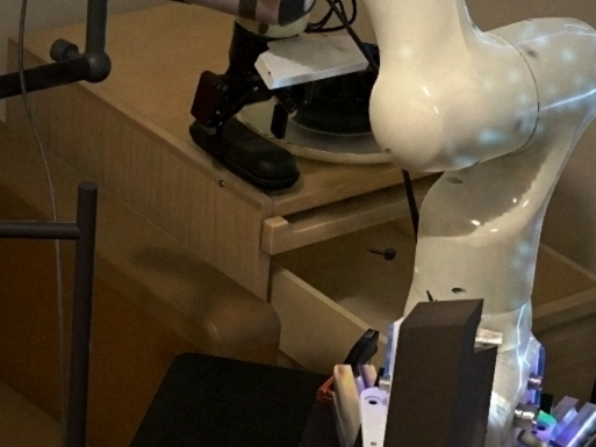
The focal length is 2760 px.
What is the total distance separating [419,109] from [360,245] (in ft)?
3.78

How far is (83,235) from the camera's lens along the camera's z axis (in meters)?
2.16

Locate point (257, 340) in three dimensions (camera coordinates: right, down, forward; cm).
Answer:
(-4.4, 12.8, 300.3)

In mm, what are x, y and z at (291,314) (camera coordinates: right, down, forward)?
(-8, 106, 3221)

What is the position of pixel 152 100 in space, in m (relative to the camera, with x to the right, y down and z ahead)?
(-0.179, -0.152, 3.397)

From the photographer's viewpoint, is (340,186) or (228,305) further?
(340,186)

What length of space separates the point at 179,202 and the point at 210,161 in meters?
0.08

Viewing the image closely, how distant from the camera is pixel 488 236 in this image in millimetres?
2453

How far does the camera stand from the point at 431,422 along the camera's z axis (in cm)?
232.1

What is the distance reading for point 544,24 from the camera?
245.6cm

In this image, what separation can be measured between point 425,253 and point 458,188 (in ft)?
0.22

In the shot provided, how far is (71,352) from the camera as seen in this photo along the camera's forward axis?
221.0cm

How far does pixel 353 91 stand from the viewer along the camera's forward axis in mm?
3341

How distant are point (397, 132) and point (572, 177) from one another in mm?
1149

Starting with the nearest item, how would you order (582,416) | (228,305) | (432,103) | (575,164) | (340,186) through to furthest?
(432,103) < (582,416) < (228,305) < (340,186) < (575,164)

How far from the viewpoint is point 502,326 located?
8.177 ft

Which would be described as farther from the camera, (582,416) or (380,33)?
(582,416)

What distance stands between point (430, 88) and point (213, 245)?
948mm

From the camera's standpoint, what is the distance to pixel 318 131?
130.24 inches

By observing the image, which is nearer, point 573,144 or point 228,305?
point 573,144

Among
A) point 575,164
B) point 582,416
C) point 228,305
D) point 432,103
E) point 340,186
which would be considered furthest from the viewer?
point 575,164

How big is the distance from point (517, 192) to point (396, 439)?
0.27 metres

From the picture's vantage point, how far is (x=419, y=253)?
250.2 cm
